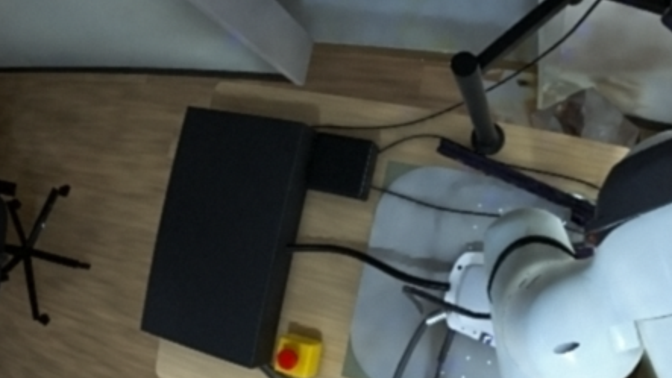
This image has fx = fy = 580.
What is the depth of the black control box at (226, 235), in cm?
113.8
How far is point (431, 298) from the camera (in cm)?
72.8
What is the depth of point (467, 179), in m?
1.07
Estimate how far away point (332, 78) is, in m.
2.03
